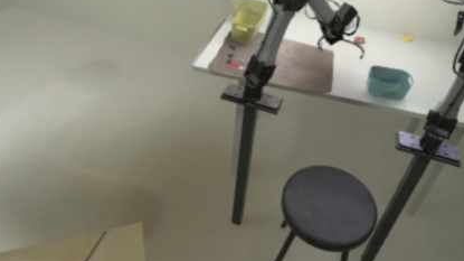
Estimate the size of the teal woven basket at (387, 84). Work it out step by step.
Actual size ≈ 16.1 cm
Edges: (366, 79), (410, 87)
Size in the image = √((410 − 366)² + (87 − 79)²) = 45 px
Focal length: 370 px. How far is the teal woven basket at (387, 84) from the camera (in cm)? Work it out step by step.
Distance = focal length × actual size / size in the image = 370 × 16.1 / 45 = 132.4 cm
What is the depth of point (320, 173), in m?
1.473
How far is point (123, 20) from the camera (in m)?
2.840
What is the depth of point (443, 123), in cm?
116.0
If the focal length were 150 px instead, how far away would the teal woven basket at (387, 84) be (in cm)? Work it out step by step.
Distance = focal length × actual size / size in the image = 150 × 16.1 / 45 = 53.7 cm
